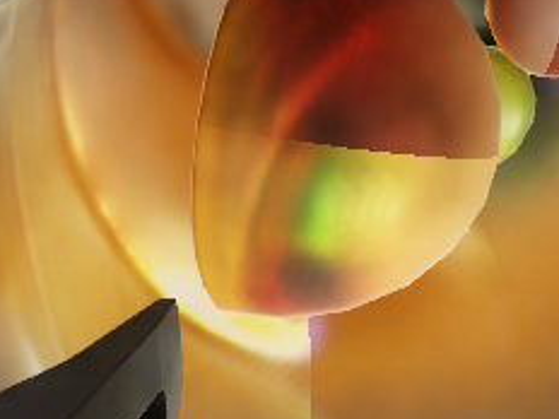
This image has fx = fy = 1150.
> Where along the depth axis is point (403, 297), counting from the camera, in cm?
The camera is 24.2 cm from point (403, 297).
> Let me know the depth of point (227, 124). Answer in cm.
Roughly 17.9 cm from the viewpoint.
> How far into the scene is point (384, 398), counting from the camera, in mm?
The camera is 231 mm from point (384, 398).
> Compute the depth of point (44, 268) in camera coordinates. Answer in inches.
I'd say 7.9 in.
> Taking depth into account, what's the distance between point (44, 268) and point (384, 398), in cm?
The distance is about 7.4 cm.
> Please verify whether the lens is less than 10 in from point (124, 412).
Yes.
